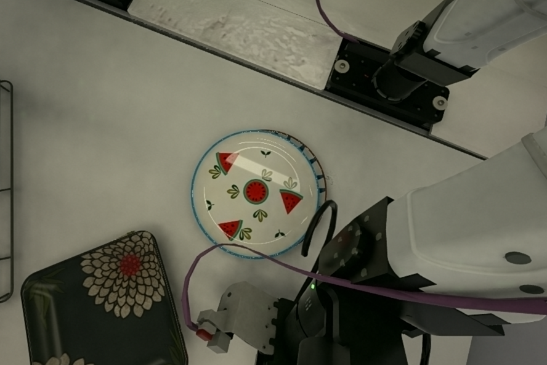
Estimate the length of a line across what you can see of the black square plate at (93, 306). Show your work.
Actual size ≈ 19.9 cm
Edges: (27, 347), (176, 306)
Apparent size = √((176 - 27)² + (347 - 306)²) = 155 px
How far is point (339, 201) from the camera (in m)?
0.361
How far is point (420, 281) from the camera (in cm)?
10.9
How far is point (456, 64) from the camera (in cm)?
23.1
